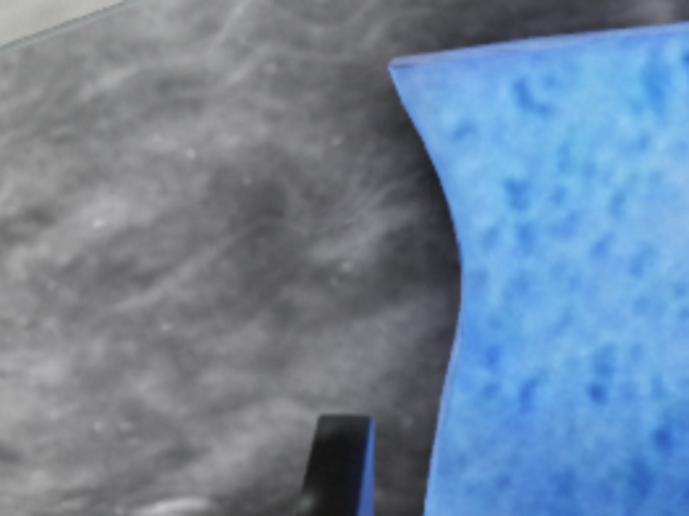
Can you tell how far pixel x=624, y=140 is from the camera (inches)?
7.1 inches.

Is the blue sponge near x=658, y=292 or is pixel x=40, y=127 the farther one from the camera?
Pixel x=40, y=127.

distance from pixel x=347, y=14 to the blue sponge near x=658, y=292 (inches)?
2.8 inches.

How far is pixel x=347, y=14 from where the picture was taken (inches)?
8.0 inches.

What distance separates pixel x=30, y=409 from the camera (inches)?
9.1 inches.

